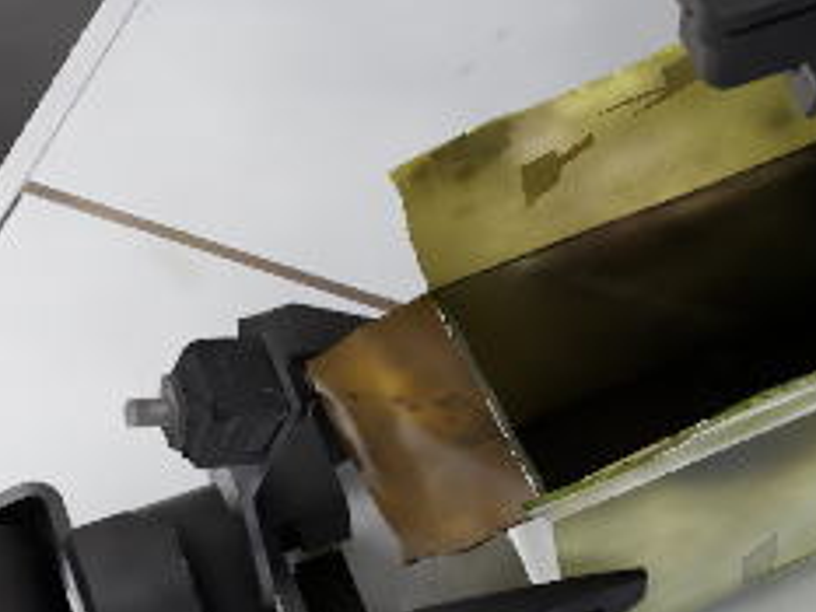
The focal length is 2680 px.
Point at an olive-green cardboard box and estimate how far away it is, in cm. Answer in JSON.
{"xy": [663, 250], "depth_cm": 77.5}
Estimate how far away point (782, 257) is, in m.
0.801
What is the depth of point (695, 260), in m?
0.783
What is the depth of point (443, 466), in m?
0.722
